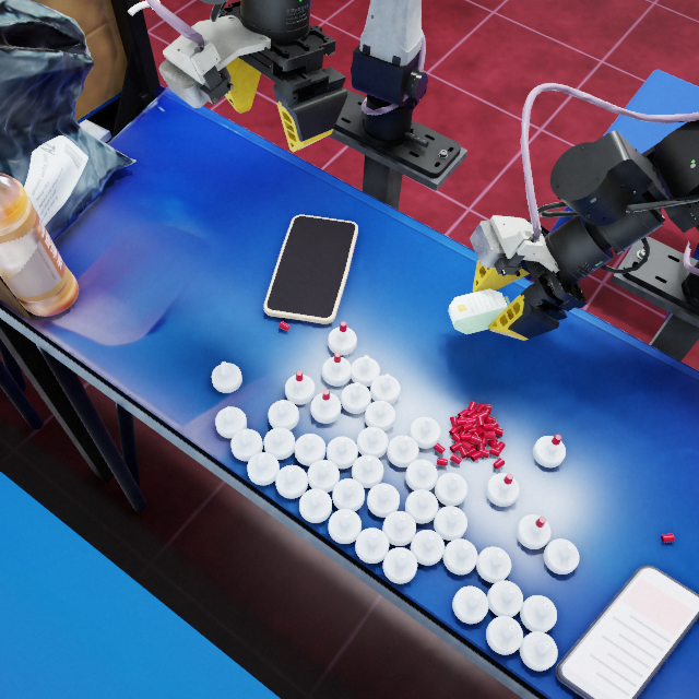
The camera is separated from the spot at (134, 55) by 1009 mm.
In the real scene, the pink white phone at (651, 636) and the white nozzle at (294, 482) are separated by 360 mm, point to point.
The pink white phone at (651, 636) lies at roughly 681 mm from the camera.
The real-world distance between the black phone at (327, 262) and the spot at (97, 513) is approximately 911 mm.
